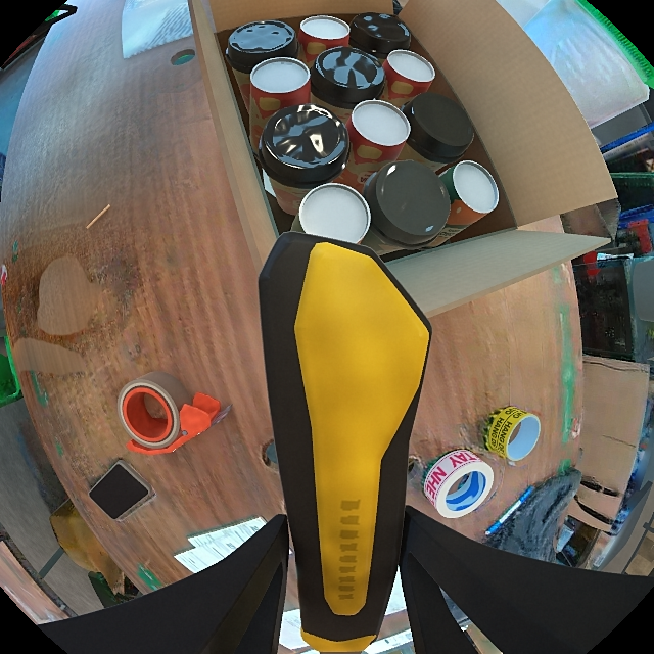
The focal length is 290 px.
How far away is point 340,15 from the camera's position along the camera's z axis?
0.688 feet

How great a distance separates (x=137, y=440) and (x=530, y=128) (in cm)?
56.4

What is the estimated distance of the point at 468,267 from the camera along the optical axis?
16.5 cm

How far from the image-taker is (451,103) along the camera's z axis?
8.68 inches

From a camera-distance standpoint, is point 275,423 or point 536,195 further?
point 536,195

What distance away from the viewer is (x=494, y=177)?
0.245 m

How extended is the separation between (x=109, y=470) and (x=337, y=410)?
1.612 feet

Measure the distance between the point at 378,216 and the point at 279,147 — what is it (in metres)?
0.101

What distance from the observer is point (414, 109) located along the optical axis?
215 millimetres

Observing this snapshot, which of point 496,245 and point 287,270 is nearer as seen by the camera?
point 287,270

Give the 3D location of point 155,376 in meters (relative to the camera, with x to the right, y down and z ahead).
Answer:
(-0.215, 0.062, 0.313)

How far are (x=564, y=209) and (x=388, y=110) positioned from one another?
0.630ft

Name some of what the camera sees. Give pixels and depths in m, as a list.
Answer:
- tape dispenser (175, 401): 0.302 m

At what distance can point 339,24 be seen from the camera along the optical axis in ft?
0.663

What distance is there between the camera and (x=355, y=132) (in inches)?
8.41

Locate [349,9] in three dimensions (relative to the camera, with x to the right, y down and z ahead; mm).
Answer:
(29, -407, 204)

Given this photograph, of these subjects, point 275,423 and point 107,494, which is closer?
point 275,423

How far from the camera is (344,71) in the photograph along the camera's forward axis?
205 millimetres
